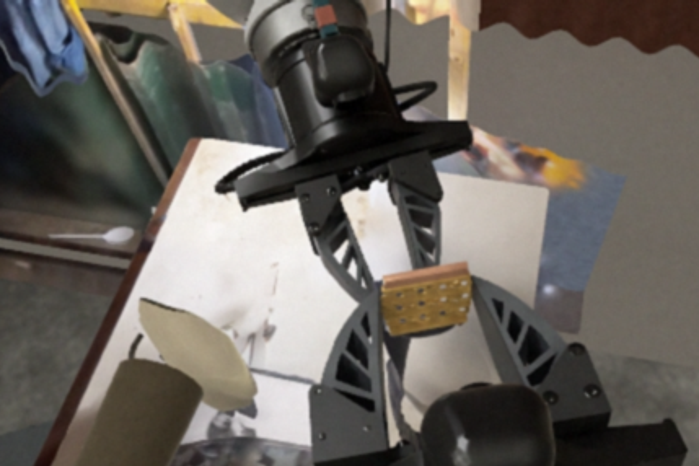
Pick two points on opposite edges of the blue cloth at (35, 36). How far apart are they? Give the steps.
Actual size ≈ 10.0 cm
Edge pixels: (4, 55), (69, 18)
Size in the image = sqrt((69 - 4)^2 + (55 - 18)^2) = 75 px
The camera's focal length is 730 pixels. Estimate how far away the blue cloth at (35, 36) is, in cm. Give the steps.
Distance from the camera = focal length * actual size / size in the image = 730 * 10.0 / 75 = 97.3 cm
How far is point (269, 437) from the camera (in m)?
0.781
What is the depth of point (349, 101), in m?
0.408
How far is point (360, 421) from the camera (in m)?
0.248
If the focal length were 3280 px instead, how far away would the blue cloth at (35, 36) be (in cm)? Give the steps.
Distance from the camera = focal length * actual size / size in the image = 3280 * 10.0 / 75 = 437.3 cm
